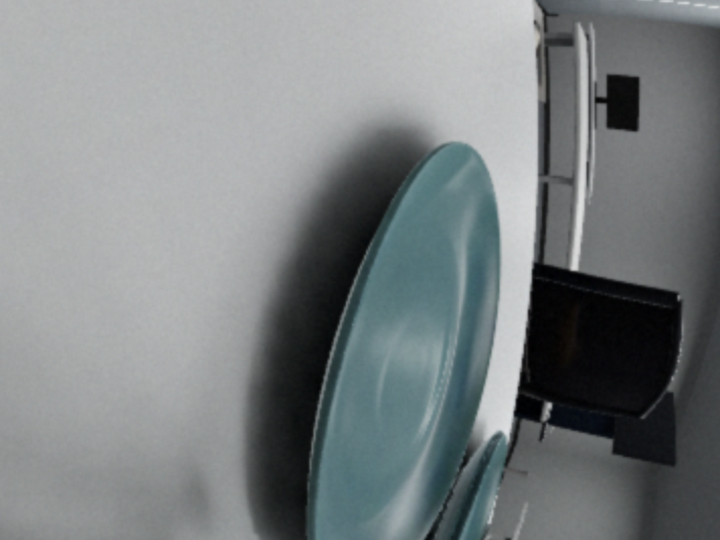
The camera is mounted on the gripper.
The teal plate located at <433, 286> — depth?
About 7.9 in
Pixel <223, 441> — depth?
About 4.0 in
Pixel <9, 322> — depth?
About 2.2 in
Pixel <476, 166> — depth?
About 7.4 in
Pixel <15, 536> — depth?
About 2.2 in
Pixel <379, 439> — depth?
About 6.8 in
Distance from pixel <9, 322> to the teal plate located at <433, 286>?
About 6.6 in
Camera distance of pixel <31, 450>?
About 2.3 in
